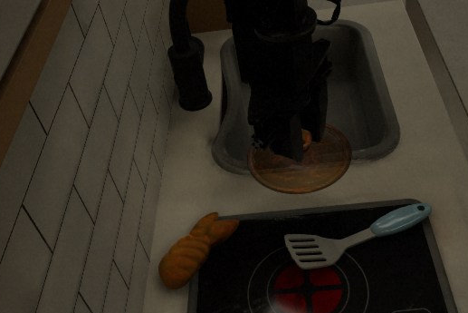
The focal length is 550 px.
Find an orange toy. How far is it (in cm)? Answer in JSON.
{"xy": [186, 257], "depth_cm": 43.8}
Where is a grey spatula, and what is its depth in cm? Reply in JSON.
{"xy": [328, 246], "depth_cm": 43.8}
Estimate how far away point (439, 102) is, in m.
0.549
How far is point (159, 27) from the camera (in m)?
0.586
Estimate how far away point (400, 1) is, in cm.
68.9
